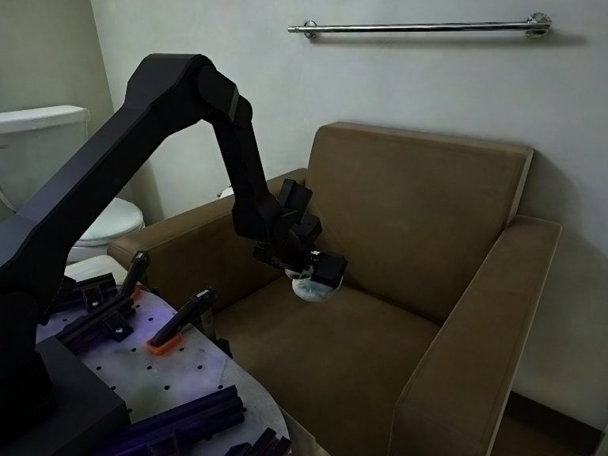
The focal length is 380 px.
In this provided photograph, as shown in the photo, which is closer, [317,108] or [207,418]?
[207,418]

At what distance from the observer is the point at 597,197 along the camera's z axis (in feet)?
2.900

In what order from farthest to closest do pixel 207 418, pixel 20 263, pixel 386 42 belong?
pixel 386 42 → pixel 207 418 → pixel 20 263

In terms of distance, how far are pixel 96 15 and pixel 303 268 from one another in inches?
72.04

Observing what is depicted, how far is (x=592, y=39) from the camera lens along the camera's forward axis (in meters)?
0.793

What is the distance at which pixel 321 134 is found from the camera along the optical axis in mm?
1126

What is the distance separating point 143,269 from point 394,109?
83.0cm

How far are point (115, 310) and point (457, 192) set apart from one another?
0.749 meters

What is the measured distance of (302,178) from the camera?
1.177 m

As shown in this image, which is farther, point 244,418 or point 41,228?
point 244,418

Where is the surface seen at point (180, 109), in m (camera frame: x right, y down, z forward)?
(-0.121, -0.117, 0.375)

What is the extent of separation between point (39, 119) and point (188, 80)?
156.1 centimetres

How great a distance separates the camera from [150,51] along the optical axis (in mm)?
1667

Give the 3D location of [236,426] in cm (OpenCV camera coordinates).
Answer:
(-6.4, 18.8, 36.0)

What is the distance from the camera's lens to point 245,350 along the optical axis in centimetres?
82.5

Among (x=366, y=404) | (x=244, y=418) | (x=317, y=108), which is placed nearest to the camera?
(x=244, y=418)

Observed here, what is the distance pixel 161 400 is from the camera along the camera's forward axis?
38.6 centimetres

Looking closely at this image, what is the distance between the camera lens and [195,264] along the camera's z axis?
0.886m

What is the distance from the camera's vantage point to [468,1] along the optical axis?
901mm

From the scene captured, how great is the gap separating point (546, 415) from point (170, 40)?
1896mm

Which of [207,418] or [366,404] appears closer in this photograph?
[207,418]

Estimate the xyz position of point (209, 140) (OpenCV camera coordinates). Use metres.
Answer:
(-0.407, -0.377, 1.639)

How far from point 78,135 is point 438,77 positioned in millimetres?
1532
